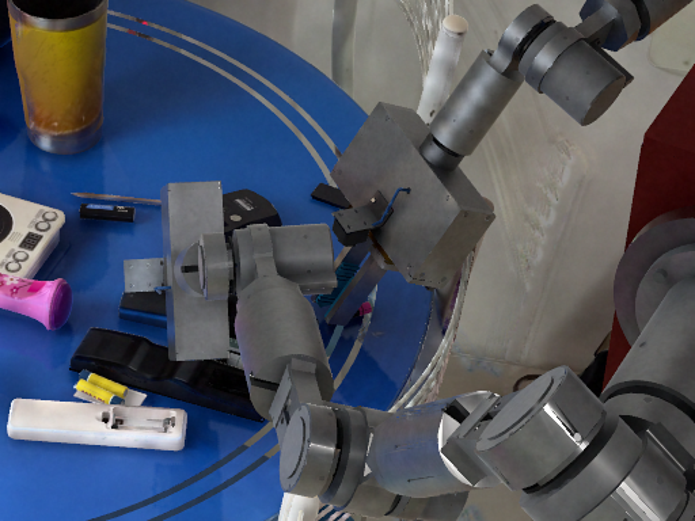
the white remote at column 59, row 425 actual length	15cm
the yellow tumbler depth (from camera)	245cm
